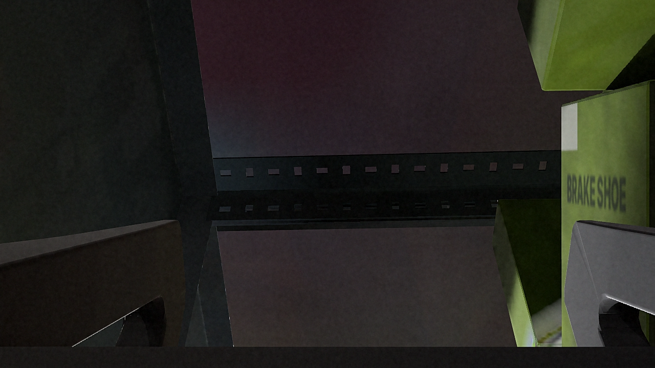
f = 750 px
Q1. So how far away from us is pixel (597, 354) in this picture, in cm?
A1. about 3.8 centimeters

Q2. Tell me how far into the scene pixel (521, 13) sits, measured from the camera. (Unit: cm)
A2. about 39.1 centimeters

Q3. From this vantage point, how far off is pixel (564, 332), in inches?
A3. about 16.3 inches

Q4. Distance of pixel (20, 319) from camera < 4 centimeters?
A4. no

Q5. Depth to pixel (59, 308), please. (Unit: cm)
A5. about 7.0 centimeters

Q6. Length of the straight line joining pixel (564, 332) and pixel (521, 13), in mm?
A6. about 174 millimeters

